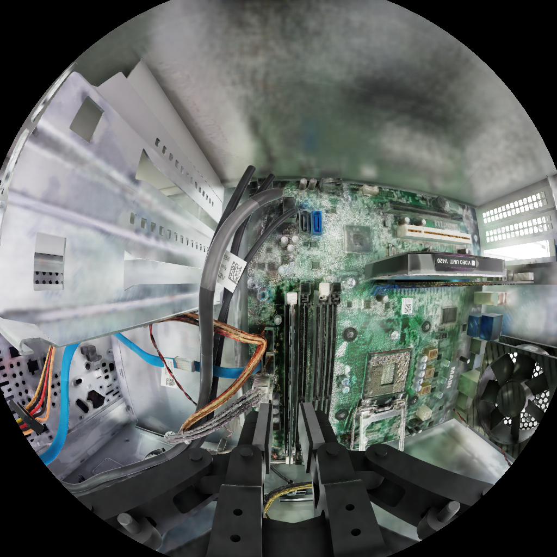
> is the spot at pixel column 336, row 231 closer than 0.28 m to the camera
Yes
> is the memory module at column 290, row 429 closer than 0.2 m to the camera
Yes
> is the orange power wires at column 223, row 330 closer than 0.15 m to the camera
Yes
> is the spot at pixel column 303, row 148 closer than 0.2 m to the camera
Yes
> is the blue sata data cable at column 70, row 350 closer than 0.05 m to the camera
No
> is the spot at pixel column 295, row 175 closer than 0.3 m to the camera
Yes
